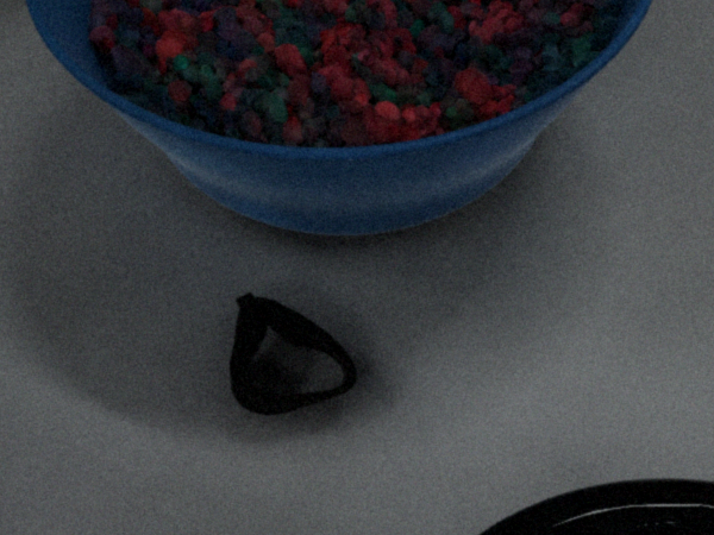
Tell me whether pixel (526, 31) is closer to the camera than pixel (639, 527). (yes/no) -> No.
quick check: pixel (87, 282) or pixel (431, 146) closer to cam? -> Pixel (431, 146).
distance from camera to pixel (215, 174)? -> 28.0 cm or so.
Depth reading at pixel (232, 502)? -> Somewhere near 26.9 cm.
I want to know how far pixel (270, 382) is from the camera. -> The camera is 29.0 cm from pixel (270, 382).
